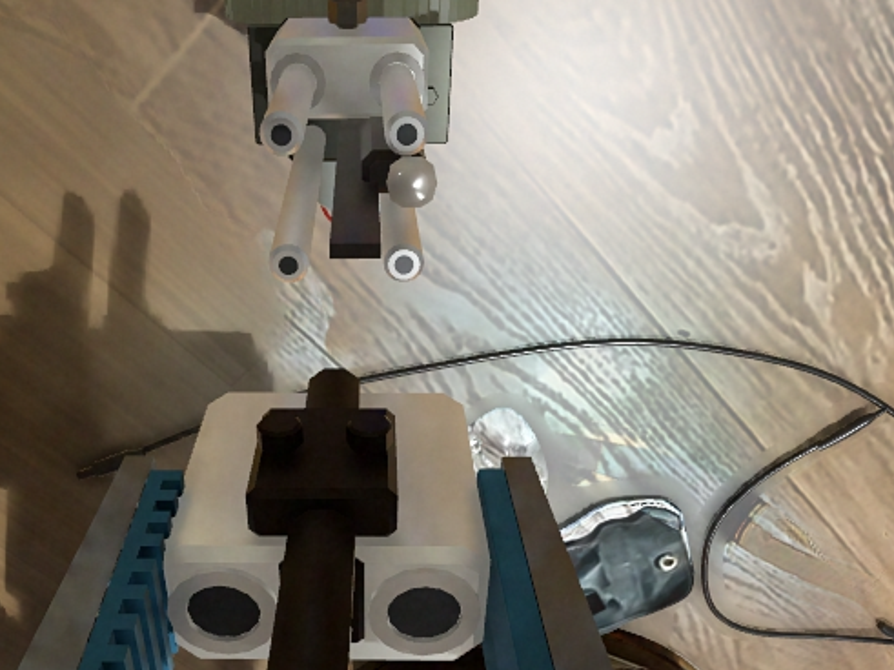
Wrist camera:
> What is the forward (approach-axis) distance from the jaw tips to the tufting gun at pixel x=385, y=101?
Approximately 8.8 cm
> What's the left-right separation from the fingertips to the tufting gun?
Right: 0.9 cm
